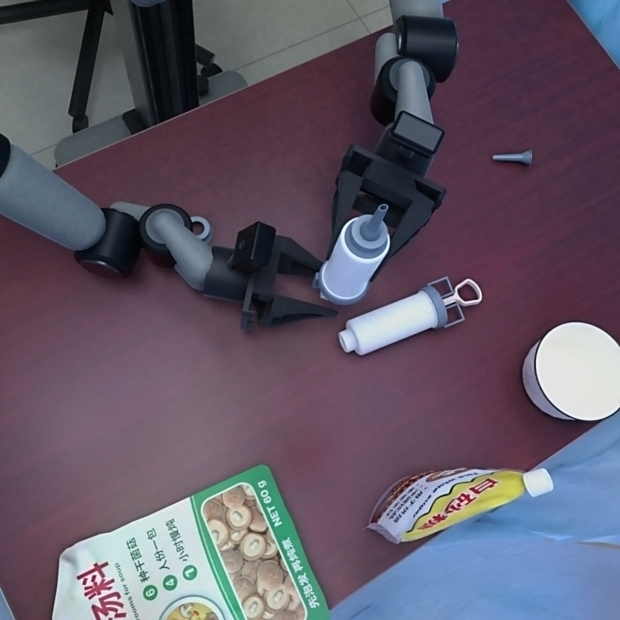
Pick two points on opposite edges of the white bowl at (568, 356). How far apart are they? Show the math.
True size ≈ 11.6 cm
Edges: (571, 321), (571, 419)
Apparent size = 419 - 321 = 98 px
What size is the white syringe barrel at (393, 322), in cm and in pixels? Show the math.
True size ≈ 11.8 cm
Edges: (341, 344), (433, 306)
Apparent size = √((433 - 341)² + (344 - 306)²) = 100 px
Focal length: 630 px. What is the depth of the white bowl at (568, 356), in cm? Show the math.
Depth = focal length × true size / apparent size = 630 × 11.6 / 98 = 74.6 cm
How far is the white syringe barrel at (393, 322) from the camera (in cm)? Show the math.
Depth = focal length × true size / apparent size = 630 × 11.8 / 100 = 74.3 cm
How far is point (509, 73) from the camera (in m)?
0.910
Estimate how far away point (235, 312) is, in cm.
76.0
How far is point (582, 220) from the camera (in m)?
0.858
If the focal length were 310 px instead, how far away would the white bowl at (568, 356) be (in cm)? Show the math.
Depth = focal length × true size / apparent size = 310 × 11.6 / 98 = 36.7 cm
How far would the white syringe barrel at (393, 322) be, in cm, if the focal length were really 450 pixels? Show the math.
Depth = focal length × true size / apparent size = 450 × 11.8 / 100 = 53.1 cm
